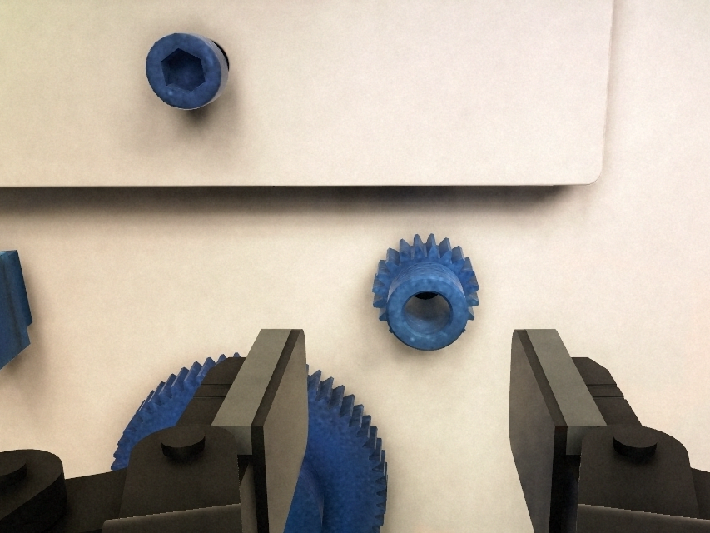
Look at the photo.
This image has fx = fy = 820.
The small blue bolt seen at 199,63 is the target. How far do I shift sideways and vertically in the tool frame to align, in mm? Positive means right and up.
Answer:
(-37, 52)
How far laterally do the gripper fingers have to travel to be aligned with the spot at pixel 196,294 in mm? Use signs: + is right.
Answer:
-47
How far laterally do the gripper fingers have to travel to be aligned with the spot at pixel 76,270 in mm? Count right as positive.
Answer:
-73
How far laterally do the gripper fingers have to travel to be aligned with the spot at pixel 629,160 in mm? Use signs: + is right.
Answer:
46
